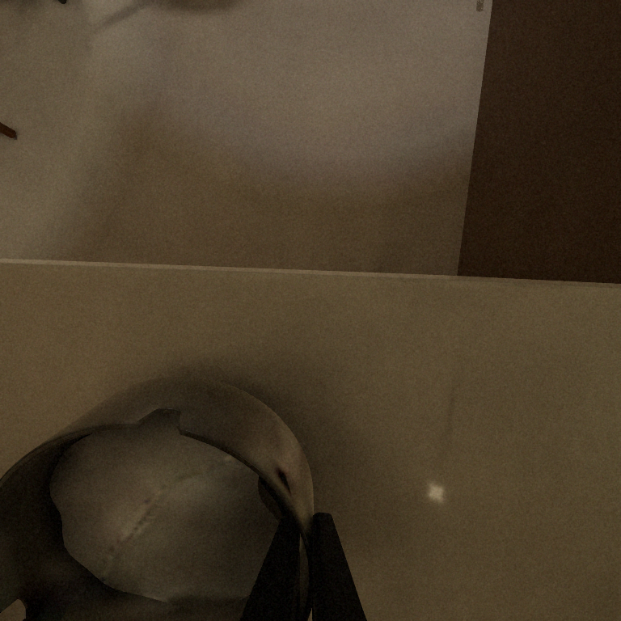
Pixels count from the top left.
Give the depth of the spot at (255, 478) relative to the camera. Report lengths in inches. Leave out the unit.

3.7

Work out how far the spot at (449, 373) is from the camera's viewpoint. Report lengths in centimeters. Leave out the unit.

12.5

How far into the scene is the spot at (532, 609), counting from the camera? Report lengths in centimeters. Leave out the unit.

14.4

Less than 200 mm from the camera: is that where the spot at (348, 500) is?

Yes.

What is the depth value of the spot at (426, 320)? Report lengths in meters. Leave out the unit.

0.121

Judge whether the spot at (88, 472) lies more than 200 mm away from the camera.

No.

